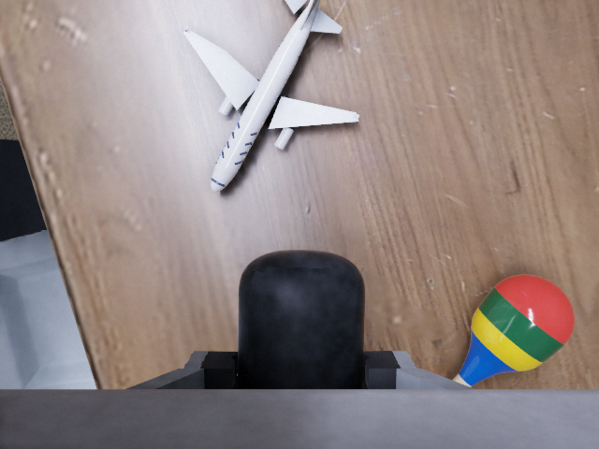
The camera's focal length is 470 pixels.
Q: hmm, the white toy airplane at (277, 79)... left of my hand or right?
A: Left.
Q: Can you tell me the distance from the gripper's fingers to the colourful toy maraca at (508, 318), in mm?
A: 201 millimetres.
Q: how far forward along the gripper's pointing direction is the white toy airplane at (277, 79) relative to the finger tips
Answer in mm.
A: 163 millimetres.
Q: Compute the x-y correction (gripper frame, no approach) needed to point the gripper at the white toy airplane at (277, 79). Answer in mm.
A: 15 millimetres left, 128 millimetres up.
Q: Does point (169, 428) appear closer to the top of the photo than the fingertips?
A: No.
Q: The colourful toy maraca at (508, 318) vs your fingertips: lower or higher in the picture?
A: Higher.
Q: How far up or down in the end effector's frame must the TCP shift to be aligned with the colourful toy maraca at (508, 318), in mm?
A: 27 millimetres down.
